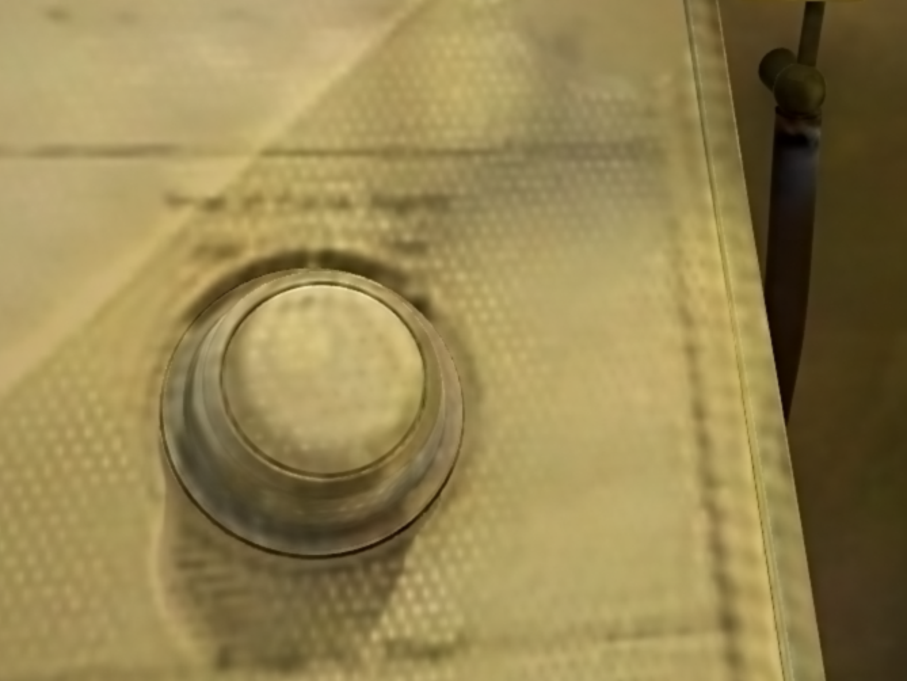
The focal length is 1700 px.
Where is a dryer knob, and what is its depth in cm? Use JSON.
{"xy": [358, 422], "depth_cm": 26.9}
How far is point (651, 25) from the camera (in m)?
0.329
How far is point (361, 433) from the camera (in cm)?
26.8
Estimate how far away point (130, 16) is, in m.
0.301
